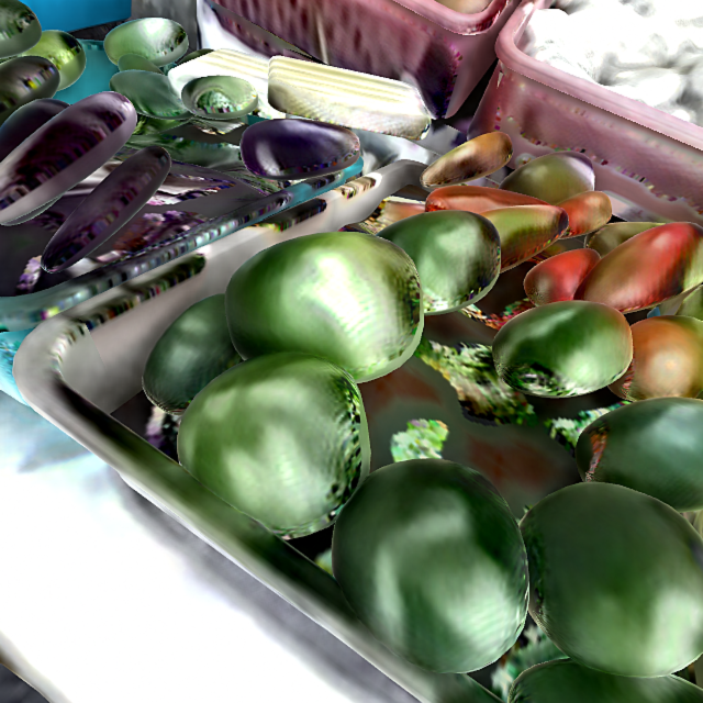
How far off is the pale green vegetable near (x=145, y=32) from the eggplant near (x=97, y=141)?
=> 0.258 m.
Depth estimate for the eggplant near (x=97, y=141), please.
=> 0.170 m.
Along the viewing direction, how far away is the pale green vegetable near (x=145, y=32)?
=> 0.337 m.
Could you figure out which of point (x=494, y=657) and point (x=591, y=425) is farther away?
=> Point (x=591, y=425).
Estimate the camera's range to point (x=379, y=664).
=> 0.102 m.
distance from point (x=550, y=644) to point (x=494, y=657)?
=> 0.071 m.
How far does point (x=550, y=644) lie from the point of view of this shot?
=> 0.150 m.
i need the depth for point (x=213, y=176)
=> 0.289 m.
